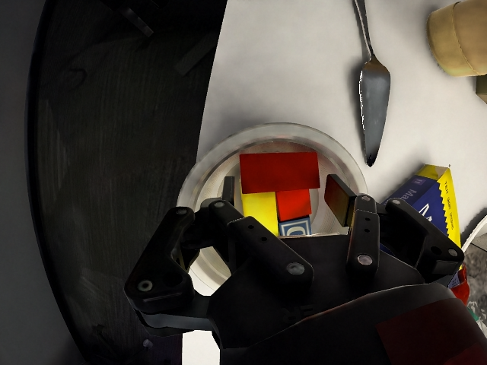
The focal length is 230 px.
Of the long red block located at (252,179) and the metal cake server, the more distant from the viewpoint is the metal cake server.
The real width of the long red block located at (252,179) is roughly 2.7 centimeters.
